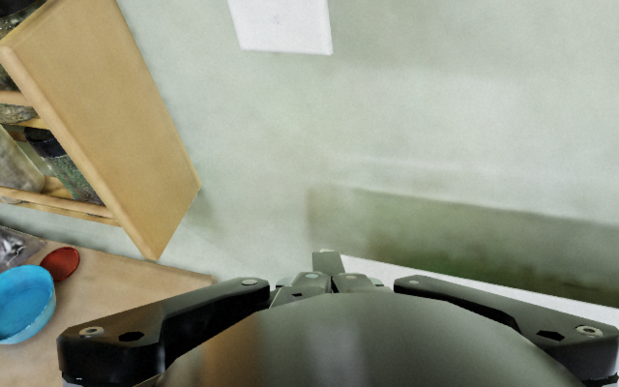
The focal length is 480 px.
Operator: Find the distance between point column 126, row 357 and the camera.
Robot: ~98mm
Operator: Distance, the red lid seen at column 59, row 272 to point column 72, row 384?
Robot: ~677mm
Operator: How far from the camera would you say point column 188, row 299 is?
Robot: ~127mm
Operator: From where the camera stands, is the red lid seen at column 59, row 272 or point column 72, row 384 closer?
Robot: point column 72, row 384
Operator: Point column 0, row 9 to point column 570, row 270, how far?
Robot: ~480mm
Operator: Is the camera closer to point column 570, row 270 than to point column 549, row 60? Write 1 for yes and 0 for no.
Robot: 0
